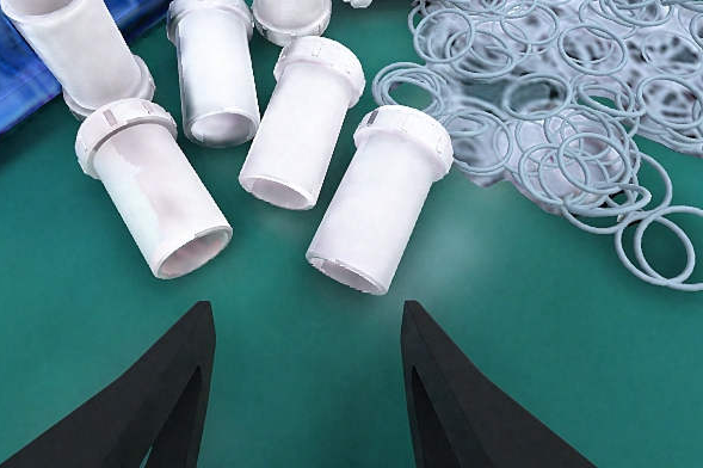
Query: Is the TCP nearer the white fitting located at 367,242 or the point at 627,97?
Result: the white fitting located at 367,242
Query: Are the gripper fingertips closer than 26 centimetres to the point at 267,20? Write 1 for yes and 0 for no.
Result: 1
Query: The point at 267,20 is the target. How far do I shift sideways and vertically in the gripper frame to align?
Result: 1.7 centimetres to the left / 5.1 centimetres up
